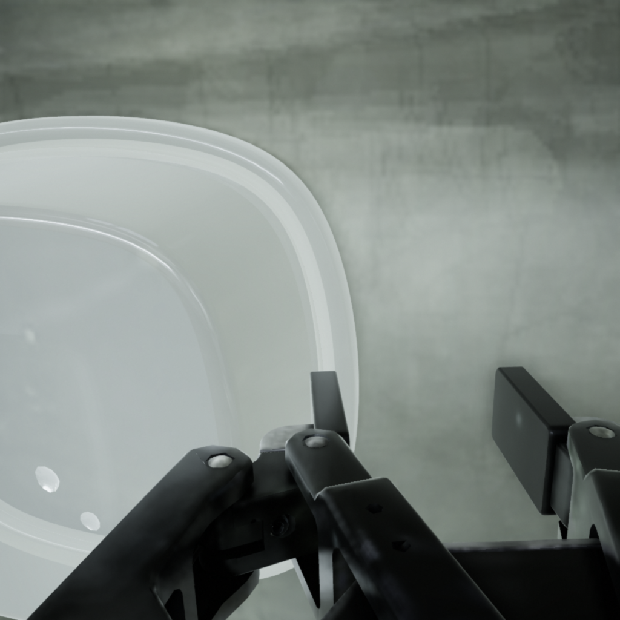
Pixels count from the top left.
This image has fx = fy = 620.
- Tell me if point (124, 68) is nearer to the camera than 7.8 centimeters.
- No.
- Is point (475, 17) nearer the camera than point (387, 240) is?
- Yes.
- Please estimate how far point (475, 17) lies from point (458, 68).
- 1.3 centimeters.
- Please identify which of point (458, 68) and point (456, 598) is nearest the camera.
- Point (456, 598).
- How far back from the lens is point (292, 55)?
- 17.7 centimeters.
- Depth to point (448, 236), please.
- 18.1 centimeters.
